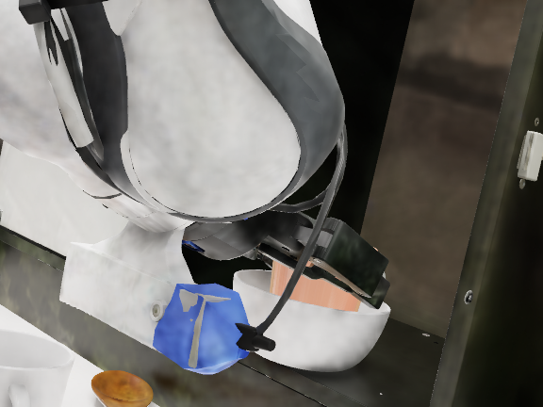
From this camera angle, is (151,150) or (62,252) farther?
(62,252)

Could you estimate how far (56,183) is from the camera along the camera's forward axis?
2.571 feet

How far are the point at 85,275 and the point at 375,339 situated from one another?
0.206m

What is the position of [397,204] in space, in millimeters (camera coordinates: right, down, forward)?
(131, 1, 831)

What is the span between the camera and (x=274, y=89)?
27.6 centimetres

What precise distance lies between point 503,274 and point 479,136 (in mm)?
313

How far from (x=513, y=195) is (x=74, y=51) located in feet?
0.979

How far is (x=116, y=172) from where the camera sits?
30.1cm

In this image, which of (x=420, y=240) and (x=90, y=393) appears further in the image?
(x=420, y=240)

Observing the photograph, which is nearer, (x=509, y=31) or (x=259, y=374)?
(x=259, y=374)

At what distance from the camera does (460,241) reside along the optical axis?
0.773 meters

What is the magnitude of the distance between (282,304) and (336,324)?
15.1 centimetres

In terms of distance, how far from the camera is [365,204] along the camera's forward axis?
0.856m

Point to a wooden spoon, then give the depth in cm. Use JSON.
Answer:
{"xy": [136, 388], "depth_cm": 65.4}

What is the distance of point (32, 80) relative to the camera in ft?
1.175

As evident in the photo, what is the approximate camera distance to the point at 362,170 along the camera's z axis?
0.841 meters

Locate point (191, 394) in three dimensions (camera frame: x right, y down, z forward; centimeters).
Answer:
(-6.2, 14.8, 62.6)

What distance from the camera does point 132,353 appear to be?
0.684 metres
